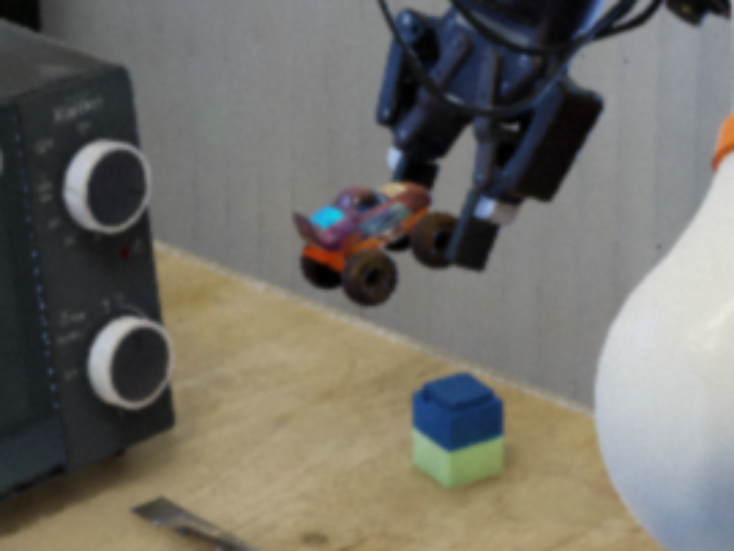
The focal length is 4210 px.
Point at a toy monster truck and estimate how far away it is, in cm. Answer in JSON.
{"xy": [331, 244], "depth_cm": 200.1}
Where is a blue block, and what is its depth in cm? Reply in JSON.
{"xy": [457, 407], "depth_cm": 200.9}
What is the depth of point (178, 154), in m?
3.77
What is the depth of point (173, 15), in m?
3.72
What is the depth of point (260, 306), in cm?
220.5
